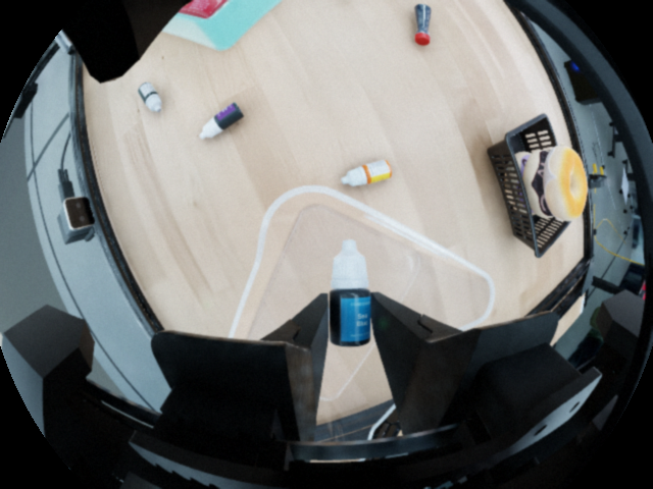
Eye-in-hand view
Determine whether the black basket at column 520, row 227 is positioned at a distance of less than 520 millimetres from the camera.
yes
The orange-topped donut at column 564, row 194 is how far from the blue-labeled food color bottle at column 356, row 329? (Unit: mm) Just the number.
244
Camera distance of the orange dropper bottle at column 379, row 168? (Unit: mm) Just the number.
203
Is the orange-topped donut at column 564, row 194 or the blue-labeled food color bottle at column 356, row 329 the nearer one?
blue-labeled food color bottle
